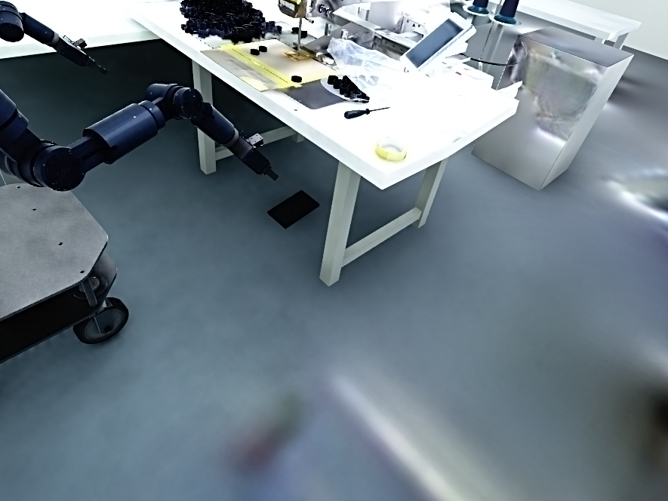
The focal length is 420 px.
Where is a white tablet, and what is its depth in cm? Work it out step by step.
Location: (440, 48)
Edges: (413, 110), (448, 16)
Size in the image = sqrt((448 - 413)^2 + (110 - 16)^2) = 100 px
Actual size ≈ 32.7 cm
Distance = focal length * actual size / size in the image = 420 * 32.7 / 100 = 137.3 cm
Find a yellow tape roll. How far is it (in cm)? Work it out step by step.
Location: (386, 140)
Edges: (375, 145), (406, 153)
Size in the image = sqrt((406 - 375)^2 + (153 - 145)^2) = 32 px
Actual size ≈ 8.5 cm
Distance = focal length * actual size / size in the image = 420 * 8.5 / 32 = 111.6 cm
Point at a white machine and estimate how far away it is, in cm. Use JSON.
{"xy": [384, 14], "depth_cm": 191.1}
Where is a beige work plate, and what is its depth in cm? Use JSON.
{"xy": [281, 72], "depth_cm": 149.3}
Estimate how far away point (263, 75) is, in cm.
145.1
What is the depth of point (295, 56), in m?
1.607
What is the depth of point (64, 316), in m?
1.204
